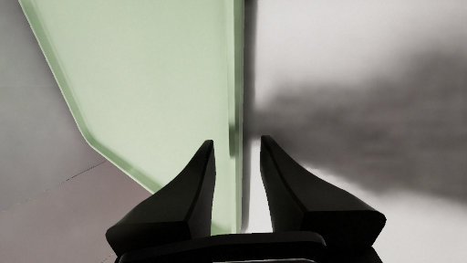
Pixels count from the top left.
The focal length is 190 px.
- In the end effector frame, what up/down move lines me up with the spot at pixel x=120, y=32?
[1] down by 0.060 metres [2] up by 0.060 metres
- [2]
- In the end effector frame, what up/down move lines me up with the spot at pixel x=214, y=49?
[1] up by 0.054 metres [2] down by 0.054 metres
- [1]
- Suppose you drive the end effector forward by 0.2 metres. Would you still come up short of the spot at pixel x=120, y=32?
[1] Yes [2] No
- [2]
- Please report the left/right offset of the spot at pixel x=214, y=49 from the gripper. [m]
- left by 0.013 metres
